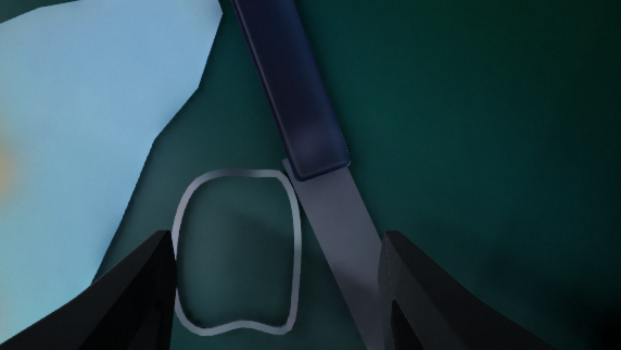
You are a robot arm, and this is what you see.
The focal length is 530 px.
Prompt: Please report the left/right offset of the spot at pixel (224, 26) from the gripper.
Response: Left 1.4 cm

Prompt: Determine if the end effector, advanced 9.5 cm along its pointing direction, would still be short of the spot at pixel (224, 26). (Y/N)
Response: N

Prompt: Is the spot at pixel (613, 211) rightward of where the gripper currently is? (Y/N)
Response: Y

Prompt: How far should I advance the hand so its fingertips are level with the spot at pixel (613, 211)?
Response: 2.8 cm

